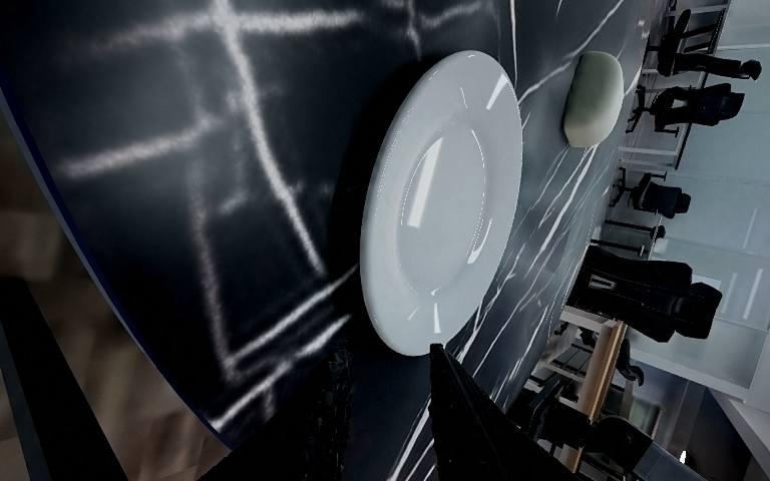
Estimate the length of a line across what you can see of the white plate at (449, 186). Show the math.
Physical span ~ 14.3 cm
Edge pixels: (403, 354), (478, 51)
Span in pixels = sqrt((478 - 403)**2 + (354 - 51)**2) = 312 px
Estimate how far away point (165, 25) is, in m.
0.079
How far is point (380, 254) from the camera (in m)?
0.139
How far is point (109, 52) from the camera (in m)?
0.072
